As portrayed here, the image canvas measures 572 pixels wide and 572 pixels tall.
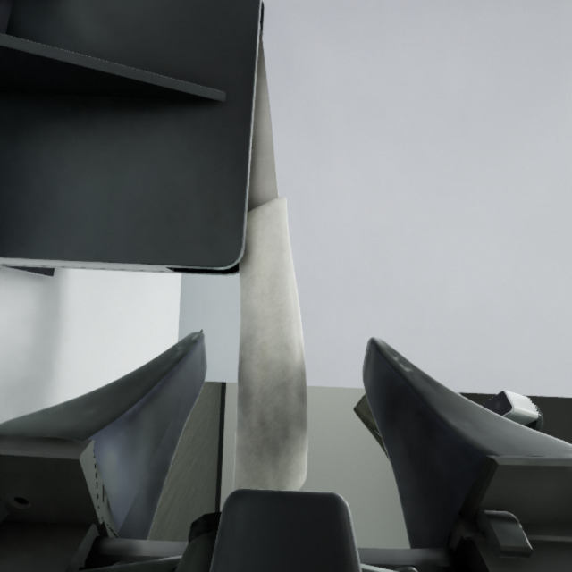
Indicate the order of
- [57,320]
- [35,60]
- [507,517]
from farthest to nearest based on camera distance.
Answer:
[57,320] → [35,60] → [507,517]

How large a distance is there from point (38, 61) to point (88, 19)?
44mm

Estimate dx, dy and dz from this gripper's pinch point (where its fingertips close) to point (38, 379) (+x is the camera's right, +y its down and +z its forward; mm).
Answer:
(-145, 26, 39)

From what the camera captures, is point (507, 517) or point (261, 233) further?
point (261, 233)

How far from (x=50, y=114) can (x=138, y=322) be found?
18.9 centimetres

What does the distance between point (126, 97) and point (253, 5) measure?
7.6 cm

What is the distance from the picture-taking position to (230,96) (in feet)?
0.408

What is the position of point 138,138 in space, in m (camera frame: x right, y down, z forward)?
(-0.065, -0.065, 0.121)

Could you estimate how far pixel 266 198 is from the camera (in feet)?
0.419

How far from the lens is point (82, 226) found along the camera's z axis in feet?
0.377

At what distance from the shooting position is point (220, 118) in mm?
123

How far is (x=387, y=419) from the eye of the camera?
0.309ft

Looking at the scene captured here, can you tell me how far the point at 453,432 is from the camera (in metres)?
0.060

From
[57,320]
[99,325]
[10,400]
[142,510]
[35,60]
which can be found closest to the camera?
[142,510]

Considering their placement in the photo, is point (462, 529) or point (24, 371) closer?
point (462, 529)

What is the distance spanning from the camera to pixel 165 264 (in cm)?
11.3

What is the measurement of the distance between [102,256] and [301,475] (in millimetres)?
118

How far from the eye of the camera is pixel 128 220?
116mm

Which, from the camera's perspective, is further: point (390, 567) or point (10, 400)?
point (10, 400)

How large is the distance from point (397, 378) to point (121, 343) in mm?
239

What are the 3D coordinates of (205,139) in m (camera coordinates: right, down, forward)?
(-0.036, -0.065, 0.121)

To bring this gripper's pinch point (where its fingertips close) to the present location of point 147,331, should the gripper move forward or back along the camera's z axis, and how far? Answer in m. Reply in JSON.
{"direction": "forward", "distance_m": 0.166}

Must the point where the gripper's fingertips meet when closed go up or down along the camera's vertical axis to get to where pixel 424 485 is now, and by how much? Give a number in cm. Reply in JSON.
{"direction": "down", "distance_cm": 2.1}

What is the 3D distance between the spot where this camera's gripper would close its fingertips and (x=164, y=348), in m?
0.261

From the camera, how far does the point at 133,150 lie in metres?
0.120

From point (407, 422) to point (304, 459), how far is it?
0.154 ft

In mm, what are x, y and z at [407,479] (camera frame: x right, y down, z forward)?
(35, 56, 79)
